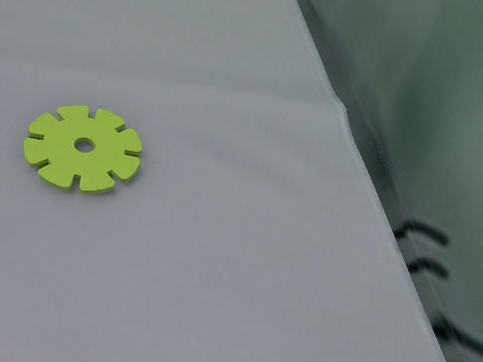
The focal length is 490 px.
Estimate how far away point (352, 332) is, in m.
0.12
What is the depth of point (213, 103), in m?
0.17
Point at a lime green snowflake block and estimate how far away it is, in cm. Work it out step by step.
Pixel: (92, 182)
Endpoints: (25, 139), (140, 160)
Span in pixels = √((140 - 25)² + (160 - 139)²) = 117 px
Physical span ≈ 3.2 cm
Distance from the camera = focal length × physical span / span in pixels = 490 × 3.2 / 117 = 13.4 cm
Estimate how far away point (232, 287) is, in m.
0.12
